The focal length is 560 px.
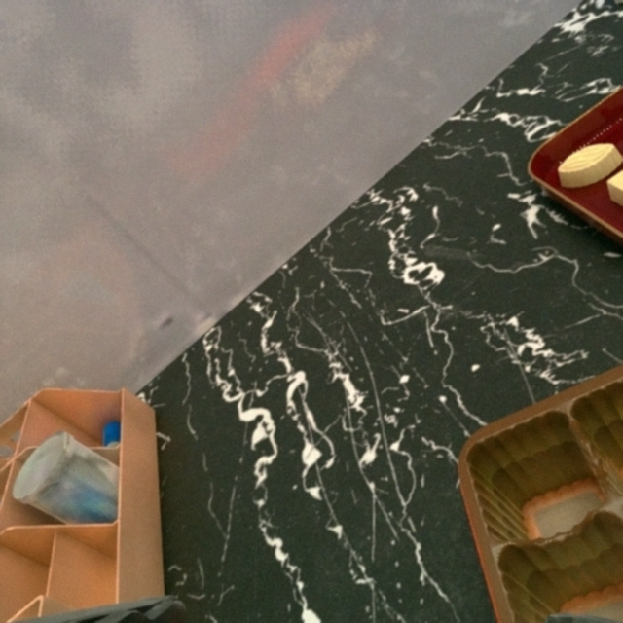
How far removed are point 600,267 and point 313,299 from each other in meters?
0.240

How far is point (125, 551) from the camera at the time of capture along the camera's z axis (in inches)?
14.33

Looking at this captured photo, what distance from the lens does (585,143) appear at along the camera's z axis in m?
0.399

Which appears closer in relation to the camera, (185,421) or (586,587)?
(586,587)

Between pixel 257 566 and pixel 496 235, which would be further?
pixel 496 235

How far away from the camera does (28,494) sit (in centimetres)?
38.4

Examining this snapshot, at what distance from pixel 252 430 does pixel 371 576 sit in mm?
167

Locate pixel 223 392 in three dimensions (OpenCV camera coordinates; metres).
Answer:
(-0.077, 0.071, 0.488)

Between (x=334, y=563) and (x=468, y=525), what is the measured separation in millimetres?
79

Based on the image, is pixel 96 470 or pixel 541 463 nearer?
pixel 541 463

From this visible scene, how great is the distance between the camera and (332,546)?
0.311 metres

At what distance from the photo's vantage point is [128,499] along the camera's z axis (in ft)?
1.334

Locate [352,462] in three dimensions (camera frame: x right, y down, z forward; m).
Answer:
(0.025, 0.093, 0.342)

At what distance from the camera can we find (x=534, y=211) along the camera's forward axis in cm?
39.2

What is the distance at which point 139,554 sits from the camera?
37.4cm

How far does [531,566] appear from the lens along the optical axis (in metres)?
0.196

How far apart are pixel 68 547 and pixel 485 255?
1.137 feet
